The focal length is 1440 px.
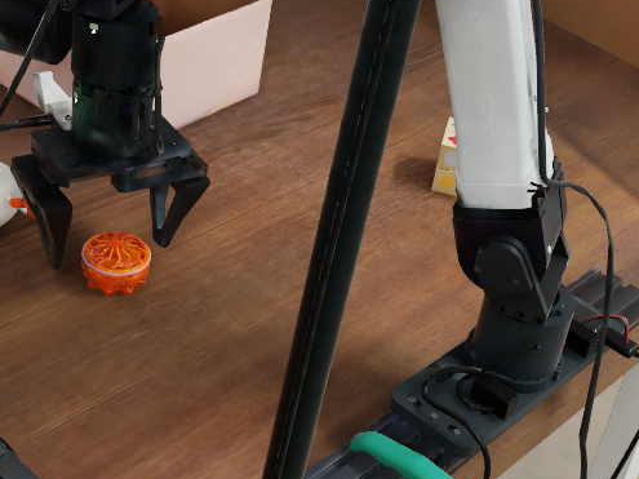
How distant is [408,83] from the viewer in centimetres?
142.5

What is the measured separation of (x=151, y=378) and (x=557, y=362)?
0.287 m

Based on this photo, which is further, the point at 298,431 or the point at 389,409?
the point at 389,409

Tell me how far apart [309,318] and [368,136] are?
0.119 meters

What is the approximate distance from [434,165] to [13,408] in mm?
485

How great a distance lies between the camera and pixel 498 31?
88.3cm

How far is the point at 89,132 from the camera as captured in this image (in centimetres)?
102.2

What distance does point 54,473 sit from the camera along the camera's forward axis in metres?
0.947

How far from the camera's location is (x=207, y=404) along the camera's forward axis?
1.019 meters

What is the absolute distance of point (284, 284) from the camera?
1.140 metres

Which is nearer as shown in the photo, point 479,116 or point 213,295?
point 479,116

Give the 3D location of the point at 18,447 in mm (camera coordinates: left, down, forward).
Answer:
(198, 137, 961)

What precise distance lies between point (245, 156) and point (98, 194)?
0.145m

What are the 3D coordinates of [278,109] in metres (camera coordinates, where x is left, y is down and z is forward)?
(0.039, -0.122, 1.350)

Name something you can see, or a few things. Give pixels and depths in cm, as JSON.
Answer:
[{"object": "orange round slotted toy", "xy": [110, 251], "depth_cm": 109.5}, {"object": "mast cable", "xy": [363, 114], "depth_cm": 67.1}]

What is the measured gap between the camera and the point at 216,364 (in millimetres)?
1053

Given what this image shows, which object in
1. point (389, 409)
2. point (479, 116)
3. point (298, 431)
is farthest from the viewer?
point (389, 409)

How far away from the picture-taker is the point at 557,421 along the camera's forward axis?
1084mm
